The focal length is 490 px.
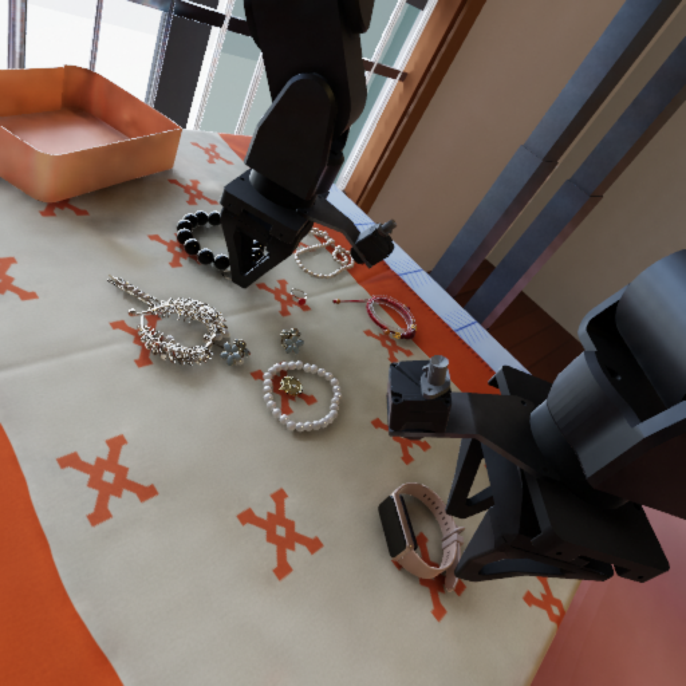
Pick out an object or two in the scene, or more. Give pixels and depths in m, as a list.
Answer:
- black bead bracelet (196,220): 0.498 m
- pink smartwatch (391,515): 0.347 m
- orange-pink tray (66,131): 0.526 m
- white pearl bracelet (265,391): 0.390 m

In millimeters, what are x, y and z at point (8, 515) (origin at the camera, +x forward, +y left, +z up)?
(258, 175, -90)

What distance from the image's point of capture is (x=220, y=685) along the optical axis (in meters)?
0.25

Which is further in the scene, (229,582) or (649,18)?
(649,18)

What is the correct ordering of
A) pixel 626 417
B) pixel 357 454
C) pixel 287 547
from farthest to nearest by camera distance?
pixel 357 454 → pixel 287 547 → pixel 626 417

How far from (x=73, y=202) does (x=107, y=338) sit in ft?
0.56

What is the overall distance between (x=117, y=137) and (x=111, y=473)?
16.91 inches

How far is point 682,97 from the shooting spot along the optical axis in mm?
676

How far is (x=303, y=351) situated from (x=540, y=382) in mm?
230

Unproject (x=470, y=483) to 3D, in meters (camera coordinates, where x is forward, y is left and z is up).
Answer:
(0.294, -0.076, -0.083)

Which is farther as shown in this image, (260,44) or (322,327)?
(322,327)

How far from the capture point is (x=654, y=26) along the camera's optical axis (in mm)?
680

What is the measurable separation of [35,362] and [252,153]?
208 millimetres

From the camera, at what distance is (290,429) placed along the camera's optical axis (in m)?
0.38

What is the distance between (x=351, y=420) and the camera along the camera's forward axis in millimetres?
419

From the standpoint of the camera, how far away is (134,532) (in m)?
0.28

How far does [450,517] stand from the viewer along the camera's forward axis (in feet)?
1.22

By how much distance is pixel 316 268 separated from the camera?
0.56 metres
